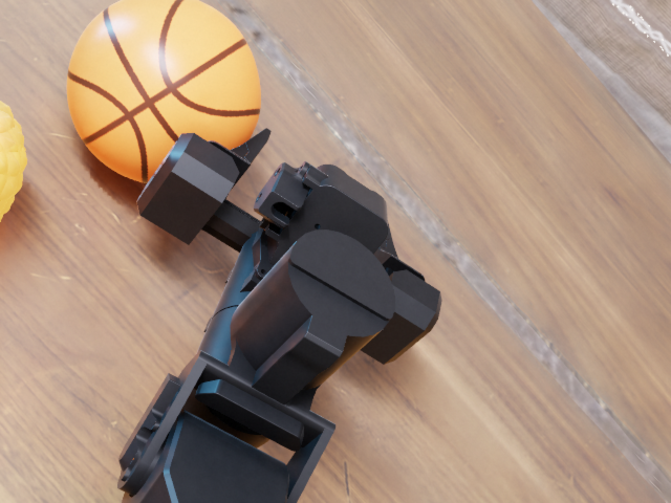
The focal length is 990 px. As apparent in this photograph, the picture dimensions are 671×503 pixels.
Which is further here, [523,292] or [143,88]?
[523,292]

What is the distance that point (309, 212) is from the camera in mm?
522

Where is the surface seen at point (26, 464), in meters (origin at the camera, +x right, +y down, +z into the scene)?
(-0.173, 0.120, 0.556)

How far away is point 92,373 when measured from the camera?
0.592 meters

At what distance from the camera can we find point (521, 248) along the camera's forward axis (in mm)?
785

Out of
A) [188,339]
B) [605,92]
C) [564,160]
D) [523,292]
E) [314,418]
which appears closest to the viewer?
[314,418]

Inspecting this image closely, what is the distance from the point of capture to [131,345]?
609mm

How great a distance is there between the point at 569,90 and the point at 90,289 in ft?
1.574

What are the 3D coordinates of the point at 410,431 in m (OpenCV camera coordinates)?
(0.051, 0.123, 0.678)

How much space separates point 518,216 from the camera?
0.797 meters

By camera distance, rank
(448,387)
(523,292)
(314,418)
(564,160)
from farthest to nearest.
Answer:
(564,160) → (523,292) → (448,387) → (314,418)

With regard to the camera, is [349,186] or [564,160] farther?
[564,160]

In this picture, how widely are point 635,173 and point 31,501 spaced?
0.586 m

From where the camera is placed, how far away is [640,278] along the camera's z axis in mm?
835

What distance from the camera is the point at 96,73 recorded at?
56.4cm

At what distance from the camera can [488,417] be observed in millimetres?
712

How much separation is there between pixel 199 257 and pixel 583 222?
1.136ft

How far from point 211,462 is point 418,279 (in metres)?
0.200

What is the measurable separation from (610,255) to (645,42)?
0.192 metres

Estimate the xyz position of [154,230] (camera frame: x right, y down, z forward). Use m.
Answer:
(-0.118, -0.014, 0.645)

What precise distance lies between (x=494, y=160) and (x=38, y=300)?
1.275 ft

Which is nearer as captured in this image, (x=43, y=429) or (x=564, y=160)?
(x=43, y=429)

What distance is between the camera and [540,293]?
30.60 inches
